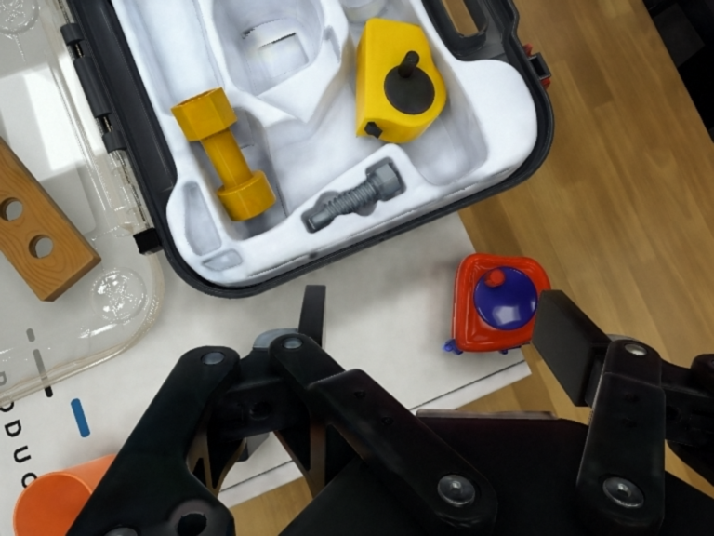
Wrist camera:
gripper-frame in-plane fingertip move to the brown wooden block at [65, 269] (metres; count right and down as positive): -0.20, 0.03
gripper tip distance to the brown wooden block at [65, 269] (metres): 0.22
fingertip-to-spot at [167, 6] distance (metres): 0.24
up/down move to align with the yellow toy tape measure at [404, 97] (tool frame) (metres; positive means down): -0.07
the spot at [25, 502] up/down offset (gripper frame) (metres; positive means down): 0.11
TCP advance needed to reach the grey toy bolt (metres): 0.09
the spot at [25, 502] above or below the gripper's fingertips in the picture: below
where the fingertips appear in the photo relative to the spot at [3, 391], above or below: above
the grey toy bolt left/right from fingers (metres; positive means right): -0.03
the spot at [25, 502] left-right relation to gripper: left
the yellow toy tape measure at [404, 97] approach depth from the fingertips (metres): 0.12
